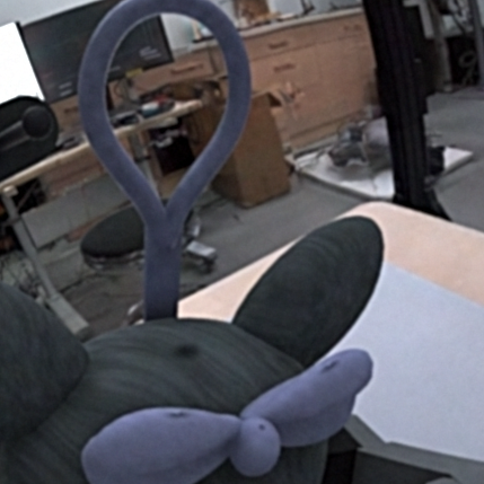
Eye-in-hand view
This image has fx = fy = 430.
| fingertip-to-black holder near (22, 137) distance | 3.4 inches. |
